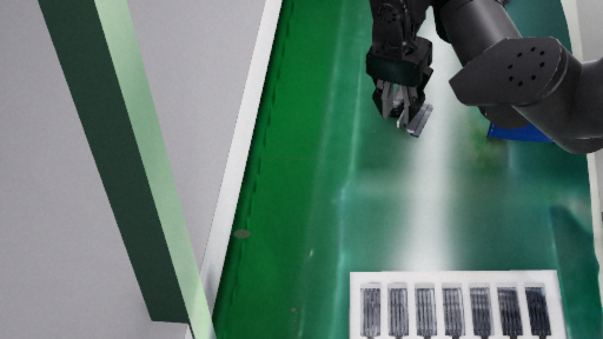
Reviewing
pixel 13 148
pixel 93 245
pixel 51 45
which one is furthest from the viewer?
pixel 51 45

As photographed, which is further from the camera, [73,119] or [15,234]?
[73,119]

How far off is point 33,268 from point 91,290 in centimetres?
5.1

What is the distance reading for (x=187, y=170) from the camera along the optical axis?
0.728 m

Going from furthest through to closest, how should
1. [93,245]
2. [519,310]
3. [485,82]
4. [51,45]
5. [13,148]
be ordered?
[519,310] > [485,82] > [51,45] > [13,148] > [93,245]

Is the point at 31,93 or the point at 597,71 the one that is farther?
the point at 597,71

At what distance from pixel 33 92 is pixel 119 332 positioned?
10.74 inches

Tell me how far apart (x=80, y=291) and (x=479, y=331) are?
0.601 meters

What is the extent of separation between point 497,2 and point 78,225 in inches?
23.86

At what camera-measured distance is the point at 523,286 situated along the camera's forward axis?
1142 mm

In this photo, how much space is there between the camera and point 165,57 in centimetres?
82.3

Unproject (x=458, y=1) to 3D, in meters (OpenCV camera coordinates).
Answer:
(0.187, -0.199, 1.089)

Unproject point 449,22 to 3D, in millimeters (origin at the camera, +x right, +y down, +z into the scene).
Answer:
(176, -175, 1092)

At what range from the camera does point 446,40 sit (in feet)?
3.784

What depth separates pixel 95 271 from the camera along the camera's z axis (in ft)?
2.188

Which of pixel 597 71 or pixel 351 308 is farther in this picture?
pixel 351 308

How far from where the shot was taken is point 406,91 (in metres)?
1.290

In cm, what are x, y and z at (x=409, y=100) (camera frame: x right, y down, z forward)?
(15.3, -9.8, 130.3)

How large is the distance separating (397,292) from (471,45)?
1.077 feet

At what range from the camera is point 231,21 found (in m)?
0.850

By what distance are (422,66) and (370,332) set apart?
14.44 inches

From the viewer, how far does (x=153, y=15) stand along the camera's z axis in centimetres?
86.4

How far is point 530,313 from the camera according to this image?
44.22 inches
